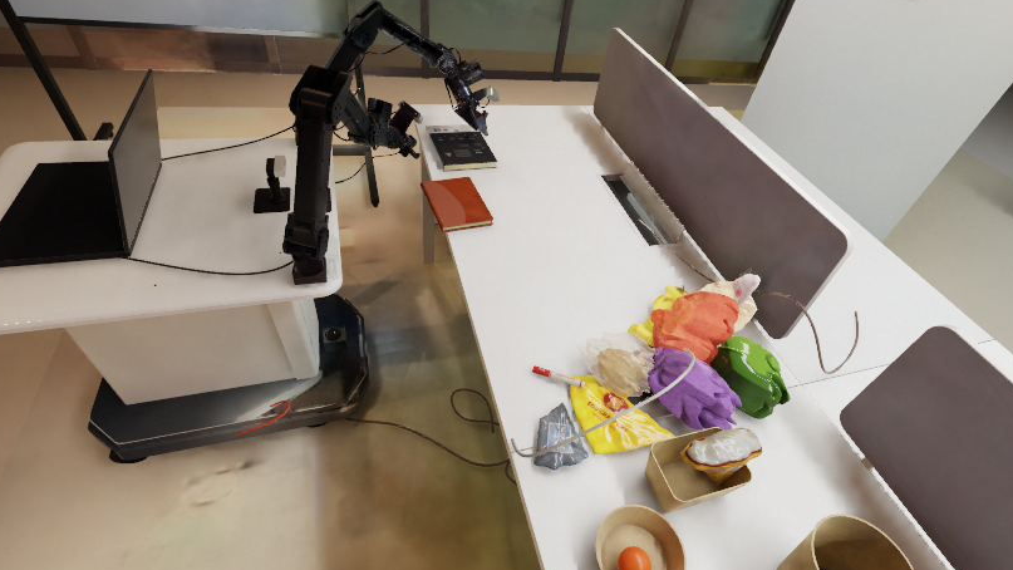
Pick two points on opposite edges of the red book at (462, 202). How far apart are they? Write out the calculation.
True span ≈ 15.2 cm
Endpoints: (430, 207), (483, 200)
Span in the image = √((483 − 430)² + (207 − 200)²) = 53 px
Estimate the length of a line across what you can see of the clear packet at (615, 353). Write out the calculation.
True span ≈ 12.3 cm
Endpoints: (610, 390), (619, 332)
Span in the image = √((619 − 610)² + (390 − 332)²) = 59 px
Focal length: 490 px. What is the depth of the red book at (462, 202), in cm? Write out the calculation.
Depth = focal length × true span ÷ span in the image = 490 × 15.2 ÷ 53 = 140.5 cm
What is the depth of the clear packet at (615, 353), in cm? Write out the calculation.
Depth = focal length × true span ÷ span in the image = 490 × 12.3 ÷ 59 = 102.2 cm
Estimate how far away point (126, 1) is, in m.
2.017
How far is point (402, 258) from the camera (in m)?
2.309
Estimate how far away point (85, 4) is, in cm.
198.5
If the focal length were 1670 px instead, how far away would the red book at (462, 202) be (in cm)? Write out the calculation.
Depth = focal length × true span ÷ span in the image = 1670 × 15.2 ÷ 53 = 478.9 cm
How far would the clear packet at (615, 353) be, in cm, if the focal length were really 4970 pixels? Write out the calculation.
Depth = focal length × true span ÷ span in the image = 4970 × 12.3 ÷ 59 = 1036.1 cm
